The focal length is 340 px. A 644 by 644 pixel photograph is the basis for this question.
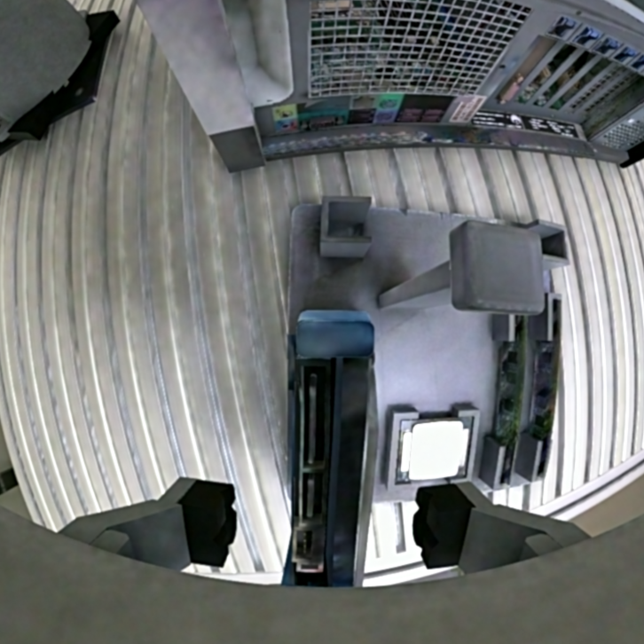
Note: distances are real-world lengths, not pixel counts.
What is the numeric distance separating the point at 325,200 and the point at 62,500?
0.355 meters

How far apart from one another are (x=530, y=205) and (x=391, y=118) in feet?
0.486

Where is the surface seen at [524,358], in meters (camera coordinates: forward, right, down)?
(0.194, 0.135, 0.024)

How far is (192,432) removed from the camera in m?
0.230

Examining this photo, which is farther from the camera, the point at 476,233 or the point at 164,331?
the point at 164,331

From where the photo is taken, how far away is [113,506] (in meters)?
0.230

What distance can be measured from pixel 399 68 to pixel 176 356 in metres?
0.287

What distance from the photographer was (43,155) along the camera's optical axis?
230 mm

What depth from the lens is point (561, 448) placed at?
0.797 ft

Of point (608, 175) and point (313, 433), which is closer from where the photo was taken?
point (313, 433)

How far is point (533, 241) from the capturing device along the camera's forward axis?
0.090m

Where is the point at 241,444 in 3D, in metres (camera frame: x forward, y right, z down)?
(0.230, -0.059, 0.090)

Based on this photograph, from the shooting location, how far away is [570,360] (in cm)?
23.6

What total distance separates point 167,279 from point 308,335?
20.4 centimetres

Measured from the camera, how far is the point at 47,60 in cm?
17.2

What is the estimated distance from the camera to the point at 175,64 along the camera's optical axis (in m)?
0.109

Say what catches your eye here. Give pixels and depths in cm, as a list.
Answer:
- hard drive (318, 377): 7.9 cm
- cpu chip (438, 456): 21.1 cm
- ram stick (545, 387): 21.0 cm
